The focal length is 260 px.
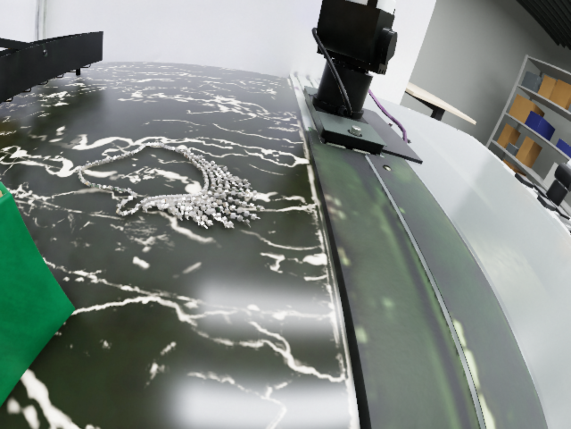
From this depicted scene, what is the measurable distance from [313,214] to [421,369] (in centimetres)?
10.8

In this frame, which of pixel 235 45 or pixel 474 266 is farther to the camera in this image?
pixel 235 45

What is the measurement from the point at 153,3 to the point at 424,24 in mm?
653

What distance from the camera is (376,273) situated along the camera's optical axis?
0.443 ft

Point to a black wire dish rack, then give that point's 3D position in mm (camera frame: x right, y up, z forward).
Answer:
(39, 56), at (-329, 211, 195)

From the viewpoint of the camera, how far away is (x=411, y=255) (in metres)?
0.153

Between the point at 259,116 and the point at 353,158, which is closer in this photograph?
the point at 353,158

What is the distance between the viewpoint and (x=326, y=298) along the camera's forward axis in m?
0.116

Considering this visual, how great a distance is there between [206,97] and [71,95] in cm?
19.9

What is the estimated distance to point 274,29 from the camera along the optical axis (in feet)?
1.628

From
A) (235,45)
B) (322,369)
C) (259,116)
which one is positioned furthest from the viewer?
(235,45)

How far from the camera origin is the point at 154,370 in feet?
0.241

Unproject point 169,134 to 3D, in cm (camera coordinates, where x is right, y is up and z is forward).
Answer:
(-10.0, 6.8, 20.4)

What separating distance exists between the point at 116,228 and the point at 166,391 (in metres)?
0.085

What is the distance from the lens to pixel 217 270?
115 mm

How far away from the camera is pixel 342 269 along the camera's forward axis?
0.433 feet

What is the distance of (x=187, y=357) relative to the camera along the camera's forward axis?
0.081 m

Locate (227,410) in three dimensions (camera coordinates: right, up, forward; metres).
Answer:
(-0.020, -0.065, 0.070)
